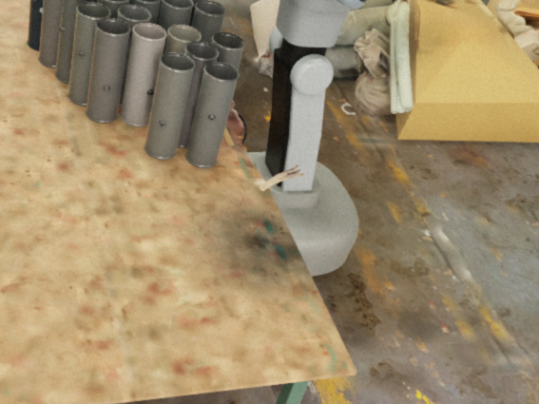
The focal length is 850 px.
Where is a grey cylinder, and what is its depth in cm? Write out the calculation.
Location: (163, 136)
Edges: (159, 159), (179, 53)
Size in the image = sqrt((179 - 159)^2 + (159 - 53)^2) = 108 px
Actual size ≈ 28.2 cm
Depth = focal length * actual size / size in the image = 850 * 28.2 / 108 = 221.9 cm
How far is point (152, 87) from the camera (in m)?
2.26
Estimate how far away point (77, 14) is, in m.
2.19
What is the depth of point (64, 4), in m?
2.28
